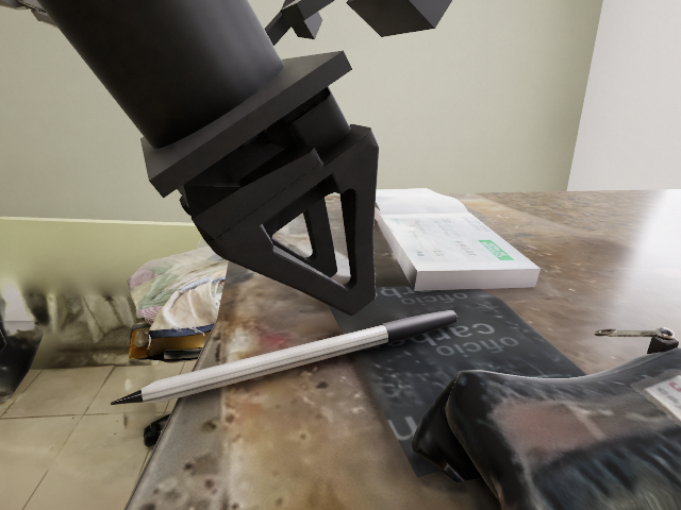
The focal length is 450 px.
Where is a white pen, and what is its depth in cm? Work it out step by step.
Pixel: (187, 387)
Opposite edges: (110, 404), (387, 331)
Span in the image = √((387 − 110)² + (404 − 331)²) = 286 px
Physical span ≈ 13.7 cm
Depth = focal length × physical span / span in the image = 450 × 13.7 / 286 = 21.6 cm
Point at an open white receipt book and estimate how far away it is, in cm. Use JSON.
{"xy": [420, 242], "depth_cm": 37.1}
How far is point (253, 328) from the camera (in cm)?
26.8
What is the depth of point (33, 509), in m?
1.41
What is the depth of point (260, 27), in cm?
15.0
